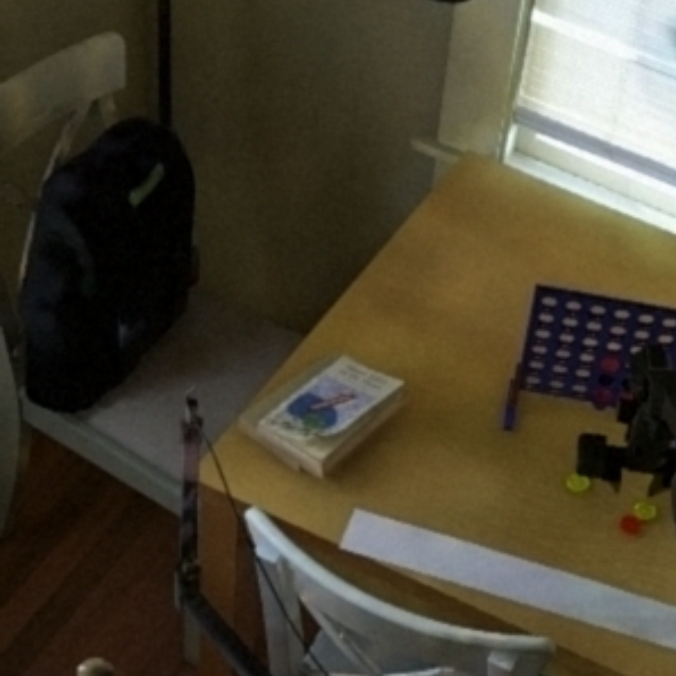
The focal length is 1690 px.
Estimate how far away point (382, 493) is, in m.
2.392
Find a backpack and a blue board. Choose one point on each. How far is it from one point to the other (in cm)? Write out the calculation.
Backpack: at (107, 296), depth ≈ 262.9 cm
Blue board: at (647, 309), depth ≈ 239.6 cm
Difference across the image ≈ 83.0 cm
Depth difference = 262.9 - 239.6 = 23.3 cm
Distance = √(difference across the image² + depth difference²) = √(83.0² + 23.3²) = 86.2 cm
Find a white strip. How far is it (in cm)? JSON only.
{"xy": [404, 547], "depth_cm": 233.0}
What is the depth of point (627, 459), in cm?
233.1
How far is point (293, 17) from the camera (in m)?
2.986
